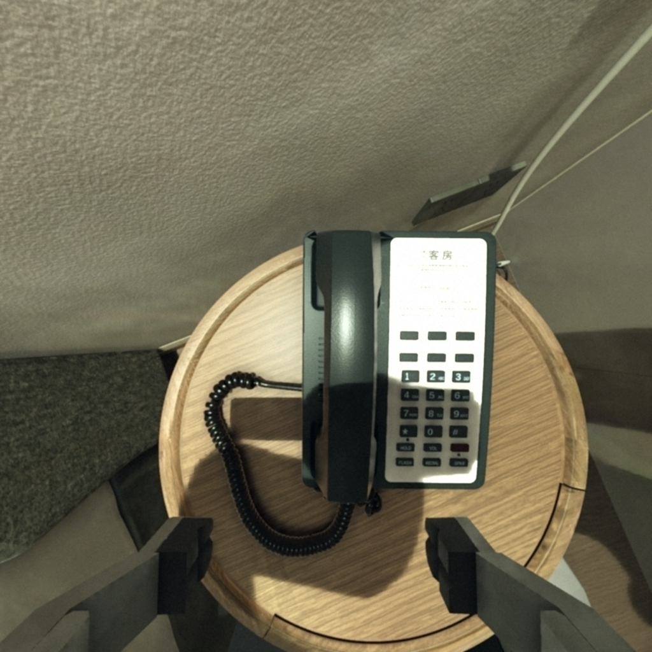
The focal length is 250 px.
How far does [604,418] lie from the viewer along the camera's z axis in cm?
67.9

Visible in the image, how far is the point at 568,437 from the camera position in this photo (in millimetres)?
230

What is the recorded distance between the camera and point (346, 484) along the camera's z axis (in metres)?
0.169

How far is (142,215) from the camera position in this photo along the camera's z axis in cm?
20.3

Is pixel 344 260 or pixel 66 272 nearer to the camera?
pixel 344 260

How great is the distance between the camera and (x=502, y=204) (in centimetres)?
62.5

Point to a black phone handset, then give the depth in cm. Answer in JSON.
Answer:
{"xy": [348, 432], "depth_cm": 15.9}

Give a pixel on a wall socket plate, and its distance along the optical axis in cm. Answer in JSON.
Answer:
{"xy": [482, 185], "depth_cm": 41.3}

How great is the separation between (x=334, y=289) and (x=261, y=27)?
0.131 meters

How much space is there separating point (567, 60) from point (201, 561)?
430mm

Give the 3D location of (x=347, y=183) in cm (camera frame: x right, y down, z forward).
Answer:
(2.4, -15.8, 27.1)

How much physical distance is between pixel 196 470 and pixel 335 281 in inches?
8.71

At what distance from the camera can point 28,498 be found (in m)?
0.325

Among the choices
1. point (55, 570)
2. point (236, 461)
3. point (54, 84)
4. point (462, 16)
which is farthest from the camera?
point (55, 570)

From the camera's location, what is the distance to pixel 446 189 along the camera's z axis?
395mm

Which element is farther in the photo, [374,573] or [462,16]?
[374,573]

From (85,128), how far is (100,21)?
5.3cm

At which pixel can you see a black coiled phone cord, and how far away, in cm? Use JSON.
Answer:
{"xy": [239, 488], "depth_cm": 21.8}

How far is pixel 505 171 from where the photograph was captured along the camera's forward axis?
402 millimetres

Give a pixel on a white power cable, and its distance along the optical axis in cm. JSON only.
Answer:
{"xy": [588, 100], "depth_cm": 21.8}

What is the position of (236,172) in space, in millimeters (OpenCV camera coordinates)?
(-72, -123, 197)
